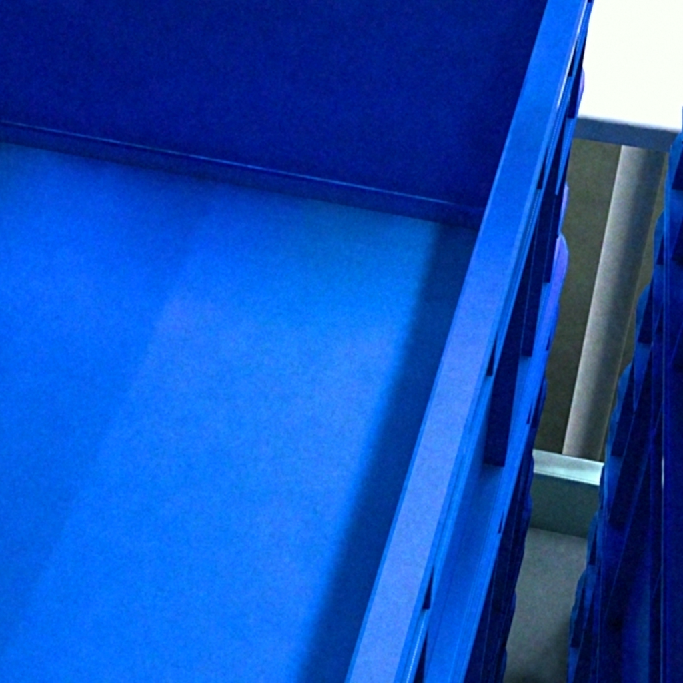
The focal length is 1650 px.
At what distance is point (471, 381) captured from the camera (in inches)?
14.68

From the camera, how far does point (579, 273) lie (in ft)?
5.77

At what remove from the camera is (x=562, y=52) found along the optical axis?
0.45m

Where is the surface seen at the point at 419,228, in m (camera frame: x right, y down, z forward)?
(0.031, -0.044, 0.643)

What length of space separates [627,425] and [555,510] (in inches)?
8.03

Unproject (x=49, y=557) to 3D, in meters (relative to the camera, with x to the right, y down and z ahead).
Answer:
(-0.095, 0.070, 0.539)

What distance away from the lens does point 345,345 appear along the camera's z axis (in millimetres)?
602

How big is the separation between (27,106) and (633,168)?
1.554 ft

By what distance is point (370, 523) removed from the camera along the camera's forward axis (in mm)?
550

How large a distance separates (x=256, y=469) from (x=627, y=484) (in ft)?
0.68

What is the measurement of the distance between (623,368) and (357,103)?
3.592ft

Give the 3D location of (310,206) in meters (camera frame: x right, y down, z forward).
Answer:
(-0.012, -0.053, 0.651)

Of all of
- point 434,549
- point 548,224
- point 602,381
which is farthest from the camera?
point 602,381

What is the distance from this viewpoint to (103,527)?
54.7cm

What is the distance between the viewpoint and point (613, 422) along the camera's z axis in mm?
765

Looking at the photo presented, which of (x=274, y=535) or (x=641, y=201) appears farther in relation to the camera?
(x=641, y=201)

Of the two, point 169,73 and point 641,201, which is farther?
point 641,201

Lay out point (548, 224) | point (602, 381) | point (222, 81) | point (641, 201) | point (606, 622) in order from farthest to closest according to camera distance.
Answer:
point (602, 381), point (641, 201), point (606, 622), point (222, 81), point (548, 224)

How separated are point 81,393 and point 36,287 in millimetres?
56

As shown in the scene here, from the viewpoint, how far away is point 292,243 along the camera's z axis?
637 mm

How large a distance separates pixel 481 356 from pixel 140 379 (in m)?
0.24

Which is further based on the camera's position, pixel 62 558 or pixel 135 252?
pixel 135 252

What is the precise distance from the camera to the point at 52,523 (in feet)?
1.80
